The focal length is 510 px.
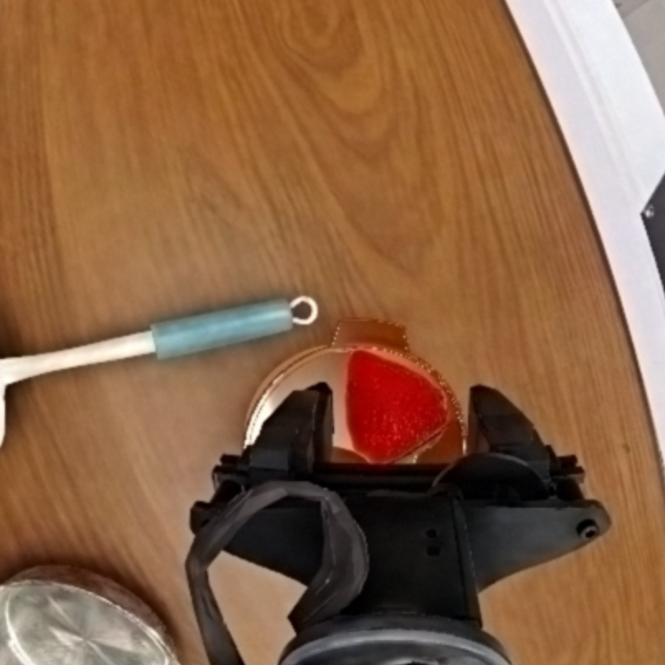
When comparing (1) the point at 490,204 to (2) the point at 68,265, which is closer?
(2) the point at 68,265

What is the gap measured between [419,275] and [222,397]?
0.103m

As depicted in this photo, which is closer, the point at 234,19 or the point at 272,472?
the point at 272,472

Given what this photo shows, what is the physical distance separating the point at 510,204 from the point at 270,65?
13.7 cm

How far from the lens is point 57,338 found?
194 millimetres

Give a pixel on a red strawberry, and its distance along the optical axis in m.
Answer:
[404, 416], 0.172 m

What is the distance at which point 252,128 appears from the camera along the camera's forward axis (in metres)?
0.209

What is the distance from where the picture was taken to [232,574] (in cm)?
21.2

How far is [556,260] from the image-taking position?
24.5cm

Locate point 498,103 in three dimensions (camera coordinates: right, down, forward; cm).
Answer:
(8.7, -11.9, 23.6)

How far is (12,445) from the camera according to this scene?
190 millimetres

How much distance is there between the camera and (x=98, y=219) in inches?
7.72

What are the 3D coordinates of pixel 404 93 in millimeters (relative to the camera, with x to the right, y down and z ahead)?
(34, -116, 224)

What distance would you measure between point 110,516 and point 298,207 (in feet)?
0.527

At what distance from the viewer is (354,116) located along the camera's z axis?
0.219 meters

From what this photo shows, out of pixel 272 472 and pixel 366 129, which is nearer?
pixel 272 472

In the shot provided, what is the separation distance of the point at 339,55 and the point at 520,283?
0.145 metres

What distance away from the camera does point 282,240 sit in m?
0.214
